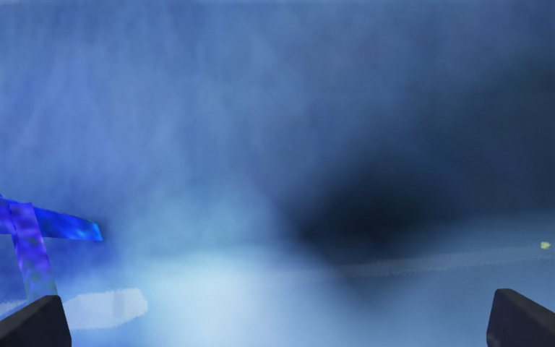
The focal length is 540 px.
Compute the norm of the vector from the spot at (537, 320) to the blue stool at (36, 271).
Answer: about 54.9 cm
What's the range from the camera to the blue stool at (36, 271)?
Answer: about 55.3 cm
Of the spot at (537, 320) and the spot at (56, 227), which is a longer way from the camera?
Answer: the spot at (56, 227)
